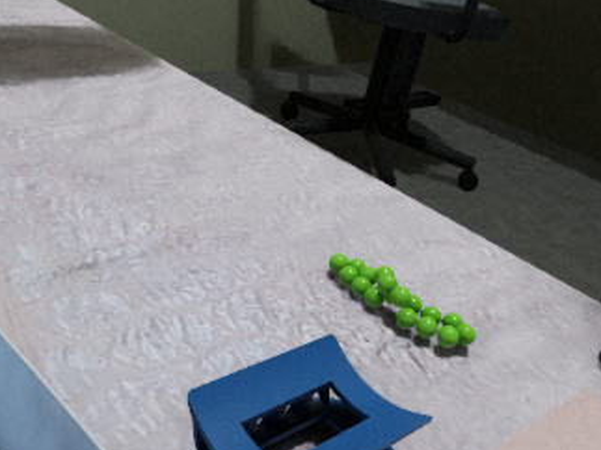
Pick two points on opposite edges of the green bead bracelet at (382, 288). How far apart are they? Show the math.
Real span ≈ 7.7 cm
Endpoints: (333, 255), (466, 345)
Span in the image = √((466 − 333)² + (345 − 255)²) = 161 px
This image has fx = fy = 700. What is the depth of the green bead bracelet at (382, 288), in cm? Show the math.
Distance = focal length × real span ÷ span in the image = 700 × 7.7 ÷ 161 = 33.5 cm
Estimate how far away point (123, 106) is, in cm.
50.1
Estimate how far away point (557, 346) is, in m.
0.338
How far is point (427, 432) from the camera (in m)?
0.267
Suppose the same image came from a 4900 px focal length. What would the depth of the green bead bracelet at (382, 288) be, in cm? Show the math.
Distance = focal length × real span ÷ span in the image = 4900 × 7.7 ÷ 161 = 234.3 cm
